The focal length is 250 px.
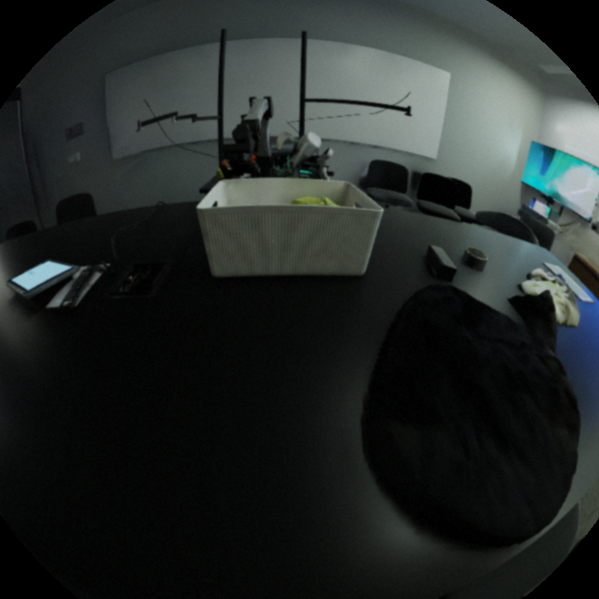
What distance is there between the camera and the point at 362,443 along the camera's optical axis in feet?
0.913

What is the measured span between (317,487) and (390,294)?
421 mm

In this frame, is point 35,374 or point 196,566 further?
point 35,374

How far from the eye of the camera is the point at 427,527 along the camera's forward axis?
180mm

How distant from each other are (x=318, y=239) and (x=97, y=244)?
808 mm

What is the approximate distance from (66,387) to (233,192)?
0.642 meters

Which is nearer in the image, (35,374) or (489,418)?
(489,418)

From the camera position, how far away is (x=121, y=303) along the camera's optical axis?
0.459 m

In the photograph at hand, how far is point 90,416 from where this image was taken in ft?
0.842

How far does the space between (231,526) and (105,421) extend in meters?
0.234

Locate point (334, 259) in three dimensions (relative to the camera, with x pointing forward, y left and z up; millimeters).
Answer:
(537, -77, 87)

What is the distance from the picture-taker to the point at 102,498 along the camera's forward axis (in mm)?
171

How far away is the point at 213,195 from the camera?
1.851 feet

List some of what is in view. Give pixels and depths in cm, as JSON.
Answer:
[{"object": "white box", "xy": [298, 237], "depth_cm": 49.4}, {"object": "tablet", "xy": [43, 275], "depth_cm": 43.9}, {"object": "black cloth", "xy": [509, 457], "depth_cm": 19.5}, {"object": "remote control", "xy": [83, 281], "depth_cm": 48.6}, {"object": "small box", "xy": [442, 262], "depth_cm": 58.8}, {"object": "white vr headset", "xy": [301, 147], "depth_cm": 96.3}]

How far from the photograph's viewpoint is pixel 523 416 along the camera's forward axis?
236mm

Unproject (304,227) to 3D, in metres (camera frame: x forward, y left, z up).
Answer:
(0.479, -0.011, 0.143)

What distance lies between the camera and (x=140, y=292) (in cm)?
48.8
